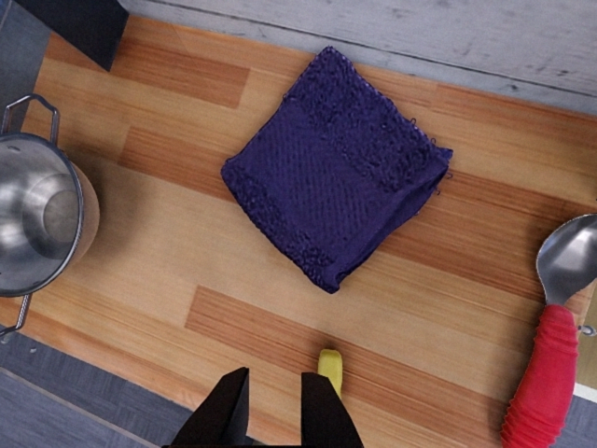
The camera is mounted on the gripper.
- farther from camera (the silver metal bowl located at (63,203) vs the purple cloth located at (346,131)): silver metal bowl
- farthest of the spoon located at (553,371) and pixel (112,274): pixel (112,274)
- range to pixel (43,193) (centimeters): 16.4
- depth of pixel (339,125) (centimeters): 13.3
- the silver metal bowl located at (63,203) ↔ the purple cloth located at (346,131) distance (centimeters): 20.7
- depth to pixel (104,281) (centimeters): 16.0
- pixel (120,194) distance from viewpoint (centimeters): 16.1
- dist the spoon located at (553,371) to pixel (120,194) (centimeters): 27.7
